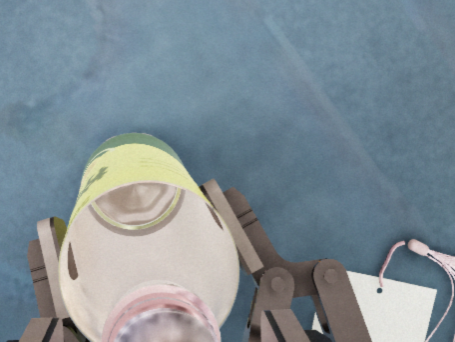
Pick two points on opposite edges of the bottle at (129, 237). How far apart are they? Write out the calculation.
Actual size ~ 5.6 cm
Opposite edges: (65, 237), (232, 237)
Apparent size = 232 - 65 = 167 px
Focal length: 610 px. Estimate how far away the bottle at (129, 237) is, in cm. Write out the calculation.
Depth = focal length * actual size / apparent size = 610 * 5.6 / 167 = 20.5 cm
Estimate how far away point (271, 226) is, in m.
0.36
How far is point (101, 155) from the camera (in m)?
0.31
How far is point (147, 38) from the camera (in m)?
0.36
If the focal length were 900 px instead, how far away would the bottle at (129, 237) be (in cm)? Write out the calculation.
Depth = focal length * actual size / apparent size = 900 * 5.6 / 167 = 30.2 cm
